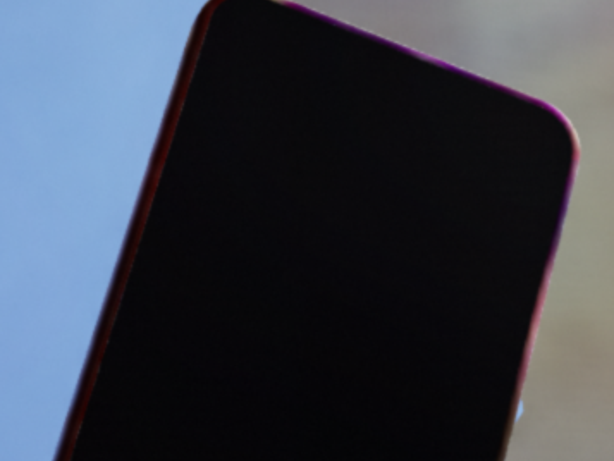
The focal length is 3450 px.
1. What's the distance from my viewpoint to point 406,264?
Roughly 736 mm from the viewpoint.
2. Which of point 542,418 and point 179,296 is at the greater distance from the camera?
Point 542,418 is further.
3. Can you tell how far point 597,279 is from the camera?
Depth: 1003 mm.
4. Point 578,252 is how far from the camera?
Close to 1005 mm.
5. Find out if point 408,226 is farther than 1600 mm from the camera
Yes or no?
no
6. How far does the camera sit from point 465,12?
Point 465,12 sits about 1026 mm away.
